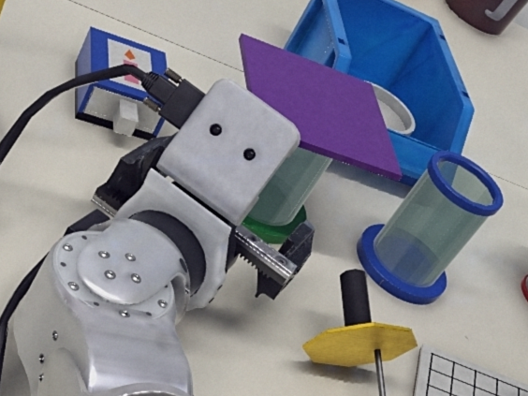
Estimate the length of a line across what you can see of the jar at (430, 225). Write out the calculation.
True size ≈ 10.5 cm
Edges: (383, 289), (476, 164)
Size in pixels = √((476 - 383)² + (289 - 164)²) = 156 px
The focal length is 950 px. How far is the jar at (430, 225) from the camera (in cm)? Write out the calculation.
Depth = focal length × true size / size in pixels = 950 × 10.5 / 156 = 63.9 cm
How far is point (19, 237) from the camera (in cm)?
51.0
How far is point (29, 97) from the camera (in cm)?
60.0
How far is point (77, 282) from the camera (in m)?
0.391
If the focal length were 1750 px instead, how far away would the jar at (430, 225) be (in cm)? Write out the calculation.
Depth = focal length × true size / size in pixels = 1750 × 10.5 / 156 = 117.8 cm
